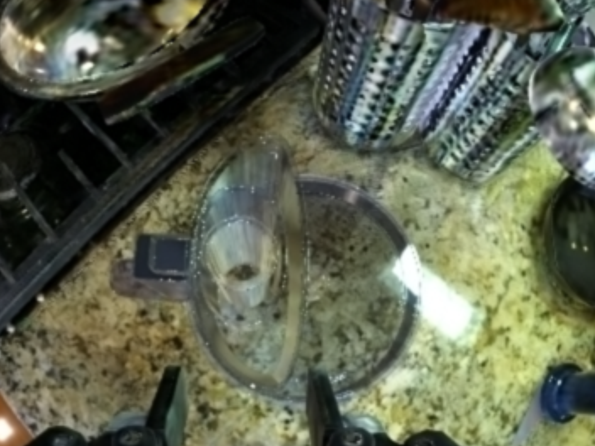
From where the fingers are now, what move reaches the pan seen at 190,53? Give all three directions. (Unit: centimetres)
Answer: left 4.5, then up 15.4, then forward 16.2
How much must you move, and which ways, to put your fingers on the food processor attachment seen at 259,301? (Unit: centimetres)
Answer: right 0.5, then up 0.7, then forward 6.7
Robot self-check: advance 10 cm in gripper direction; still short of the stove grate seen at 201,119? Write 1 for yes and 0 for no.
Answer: 1
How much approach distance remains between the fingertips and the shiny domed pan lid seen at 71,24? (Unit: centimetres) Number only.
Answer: 19.5
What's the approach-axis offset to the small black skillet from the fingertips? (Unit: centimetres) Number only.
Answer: 19.3
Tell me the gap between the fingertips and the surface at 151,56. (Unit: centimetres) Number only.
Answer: 27.7
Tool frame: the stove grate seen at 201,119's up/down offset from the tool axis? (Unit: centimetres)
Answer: up 11.1
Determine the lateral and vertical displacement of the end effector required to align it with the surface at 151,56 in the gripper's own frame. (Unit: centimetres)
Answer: left 8.6, then up 16.3
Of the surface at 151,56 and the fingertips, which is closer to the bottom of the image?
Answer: the fingertips
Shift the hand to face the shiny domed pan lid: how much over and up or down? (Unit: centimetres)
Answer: left 15.9, then up 19.5
